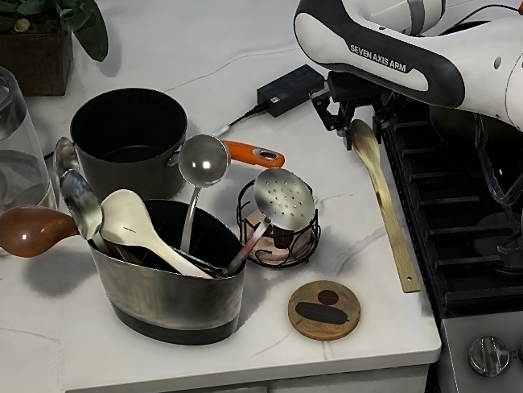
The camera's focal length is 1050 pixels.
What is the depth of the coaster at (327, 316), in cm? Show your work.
Actual size ~ 9.9 cm
Edge pixels: (288, 310), (360, 310)
Apparent size = 360 - 288 = 72 px
Distance from the camera = focal length * actual size / apparent size = 1050 * 9.9 / 72 = 144.4 cm
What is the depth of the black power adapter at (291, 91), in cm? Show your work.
Actual size ~ 5.6 cm
Edge pixels: (283, 75), (298, 105)
Apparent size = sqrt((298 - 283)**2 + (105 - 75)**2) = 34 px
Distance from the camera = focal length * actual size / apparent size = 1050 * 5.6 / 34 = 172.9 cm
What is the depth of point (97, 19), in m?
1.67
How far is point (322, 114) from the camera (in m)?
1.42
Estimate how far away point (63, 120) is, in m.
1.72
